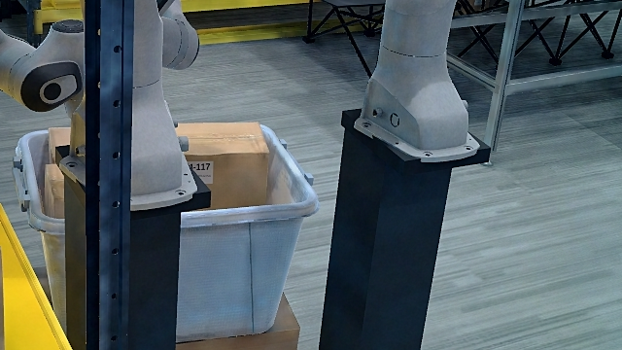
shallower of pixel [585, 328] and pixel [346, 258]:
Pixel [346, 258].
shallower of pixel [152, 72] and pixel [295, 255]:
Pixel [152, 72].
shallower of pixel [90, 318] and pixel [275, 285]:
Pixel [90, 318].
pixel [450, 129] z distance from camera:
1.65 m.
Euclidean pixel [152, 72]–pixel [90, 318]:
0.51 m.
